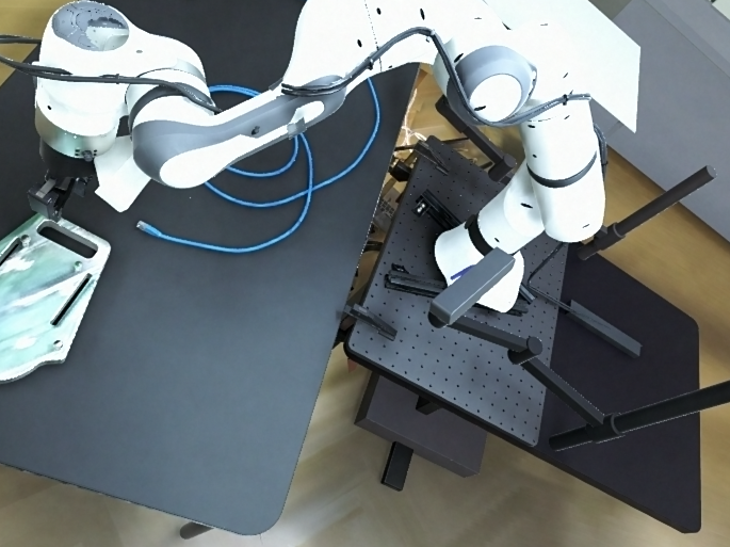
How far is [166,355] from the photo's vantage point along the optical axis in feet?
3.187

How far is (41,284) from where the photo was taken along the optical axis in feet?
3.015

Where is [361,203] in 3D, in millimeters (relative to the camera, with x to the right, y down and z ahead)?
(-5, -155, 1303)

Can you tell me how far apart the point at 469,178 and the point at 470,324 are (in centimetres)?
56.9

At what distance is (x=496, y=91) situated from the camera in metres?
0.714

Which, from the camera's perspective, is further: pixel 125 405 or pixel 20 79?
pixel 20 79

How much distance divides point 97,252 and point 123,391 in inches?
9.15

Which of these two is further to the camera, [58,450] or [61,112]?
[58,450]

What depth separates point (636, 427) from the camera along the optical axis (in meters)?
1.039

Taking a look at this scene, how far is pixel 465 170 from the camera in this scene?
1478 mm

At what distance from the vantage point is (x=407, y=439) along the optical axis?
5.998 ft

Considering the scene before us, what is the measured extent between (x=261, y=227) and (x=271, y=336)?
0.744 feet

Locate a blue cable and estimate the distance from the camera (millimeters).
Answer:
(149, 228), 1042 millimeters

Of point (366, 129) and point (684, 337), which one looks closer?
point (366, 129)

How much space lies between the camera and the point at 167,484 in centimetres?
88.3

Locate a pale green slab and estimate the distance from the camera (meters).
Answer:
(21, 290), 0.903 meters

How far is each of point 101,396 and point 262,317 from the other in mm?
293

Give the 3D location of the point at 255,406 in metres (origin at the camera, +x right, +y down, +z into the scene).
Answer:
(-0.186, 0.228, 0.994)

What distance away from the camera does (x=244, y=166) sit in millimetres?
1208
